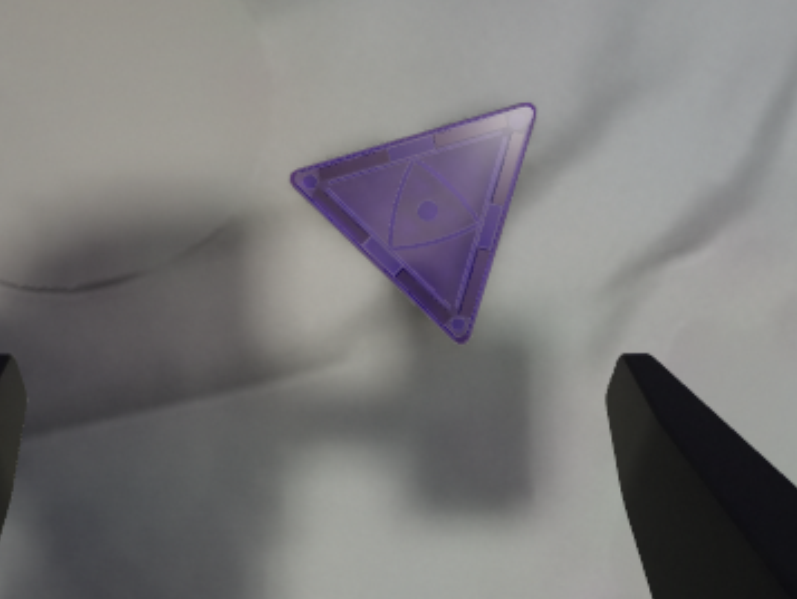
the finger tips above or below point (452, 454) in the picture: above
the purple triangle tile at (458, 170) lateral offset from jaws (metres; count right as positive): 0.042
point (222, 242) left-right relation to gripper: left
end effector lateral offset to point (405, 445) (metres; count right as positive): 0.029
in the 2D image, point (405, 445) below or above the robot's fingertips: below
